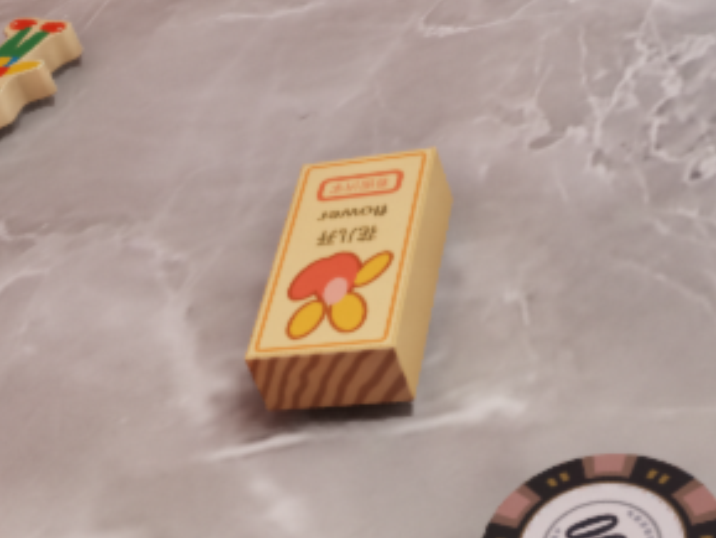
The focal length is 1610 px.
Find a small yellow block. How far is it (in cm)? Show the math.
Position in the image: (343, 216)
Endpoints: (273, 263), (435, 294)
Apparent size = √((435 − 273)² + (294 − 263)²) = 165 px
Physical size ≈ 3.2 cm
Depth = focal length × physical size / apparent size = 1610 × 3.2 / 165 = 31.2 cm
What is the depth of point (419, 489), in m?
0.288
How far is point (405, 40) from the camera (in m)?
0.393
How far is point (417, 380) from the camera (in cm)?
30.0
